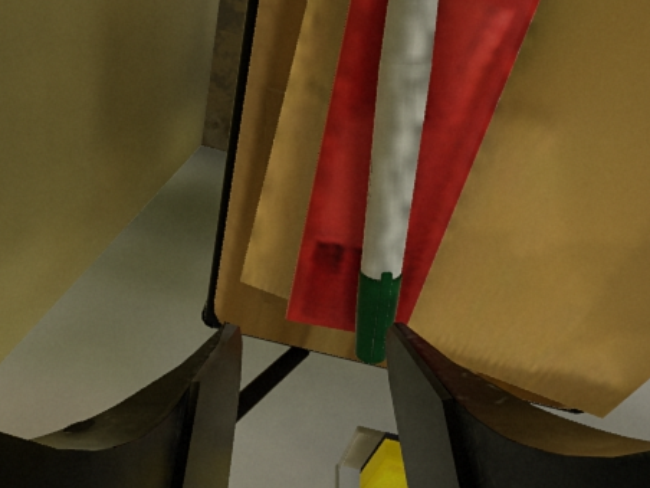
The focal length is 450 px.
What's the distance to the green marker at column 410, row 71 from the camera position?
146 mm
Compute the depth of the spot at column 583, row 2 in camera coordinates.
174 mm
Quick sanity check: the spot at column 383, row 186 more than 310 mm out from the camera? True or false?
false
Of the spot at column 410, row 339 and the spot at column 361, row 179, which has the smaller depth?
the spot at column 410, row 339
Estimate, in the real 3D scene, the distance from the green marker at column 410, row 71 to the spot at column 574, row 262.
128 mm
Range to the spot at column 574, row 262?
217 mm
